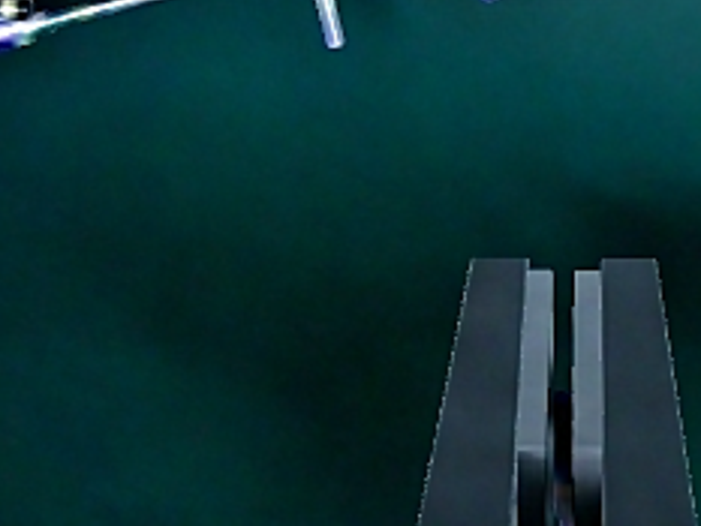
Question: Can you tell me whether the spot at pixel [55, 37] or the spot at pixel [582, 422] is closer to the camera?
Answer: the spot at pixel [582, 422]

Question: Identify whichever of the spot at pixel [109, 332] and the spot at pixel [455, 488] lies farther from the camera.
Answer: the spot at pixel [109, 332]

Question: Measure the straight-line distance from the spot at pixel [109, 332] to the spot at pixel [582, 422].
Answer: roughly 10.3 cm

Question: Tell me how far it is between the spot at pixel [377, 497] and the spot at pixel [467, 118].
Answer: roughly 6.7 cm

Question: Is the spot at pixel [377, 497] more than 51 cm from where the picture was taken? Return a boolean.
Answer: false

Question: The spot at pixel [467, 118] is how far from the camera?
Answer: roughly 22.2 cm

